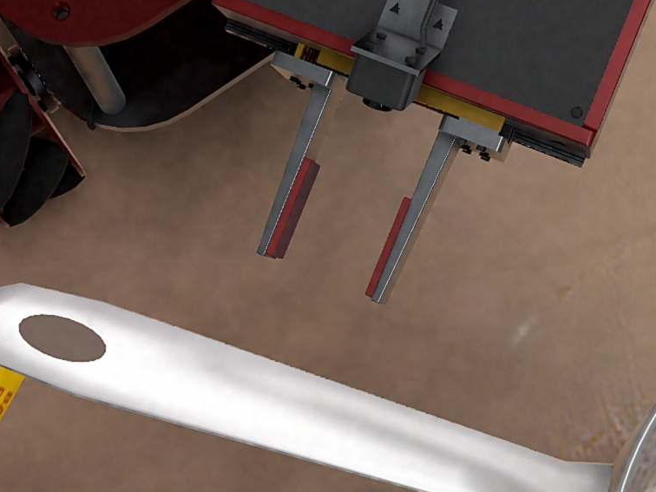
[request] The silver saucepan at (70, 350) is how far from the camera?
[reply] It's about 13.9 inches away.
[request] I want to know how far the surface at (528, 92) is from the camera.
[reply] Estimated at 23.4 inches.
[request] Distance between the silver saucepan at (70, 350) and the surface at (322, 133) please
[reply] My estimate is 11.4 inches.
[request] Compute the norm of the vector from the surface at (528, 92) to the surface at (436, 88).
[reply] Around 1.4 inches.
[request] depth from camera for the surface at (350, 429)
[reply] 14.4 inches from the camera.
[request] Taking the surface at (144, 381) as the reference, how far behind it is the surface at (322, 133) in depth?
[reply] 10.7 inches farther.
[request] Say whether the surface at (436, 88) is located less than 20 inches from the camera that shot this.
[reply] No
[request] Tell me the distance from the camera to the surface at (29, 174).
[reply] About 46.0 inches from the camera.
